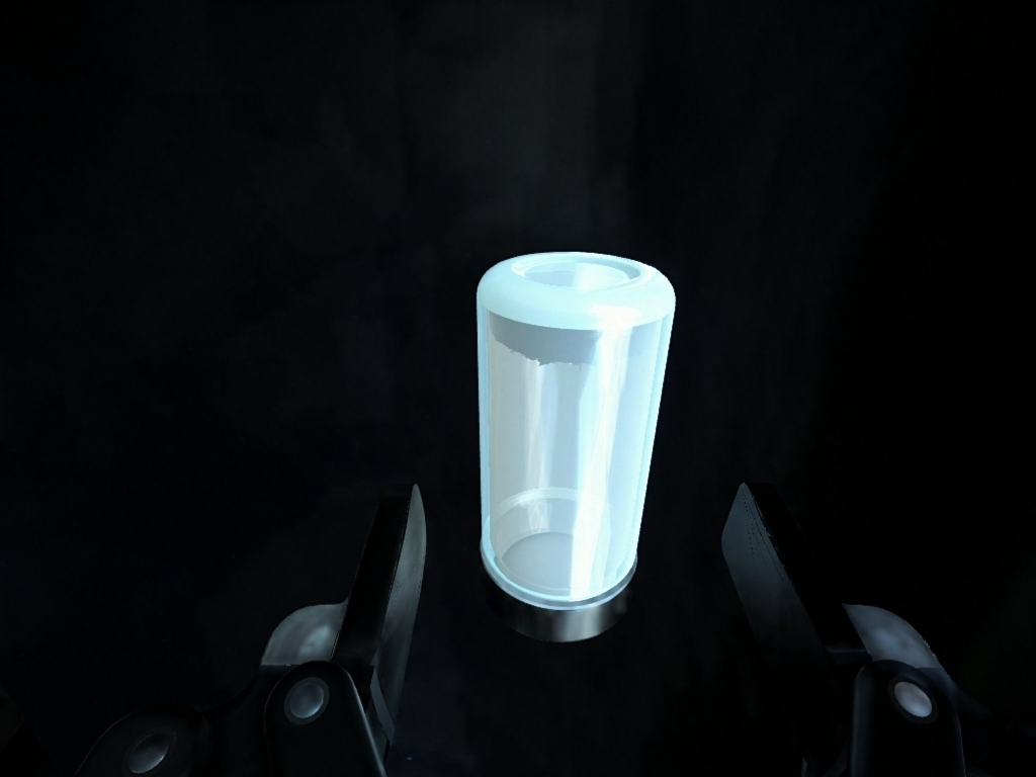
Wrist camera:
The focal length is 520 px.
What's the range from the camera to the clear bottle located at (574,450)? Report lengths in centimetres. 10.7cm
i wonder if the clear bottle located at (574,450) is wider than 2cm
(yes/no) Yes
How long is the clear bottle located at (574,450) from one end to the other? Report lengths in centimetres. 8.3cm
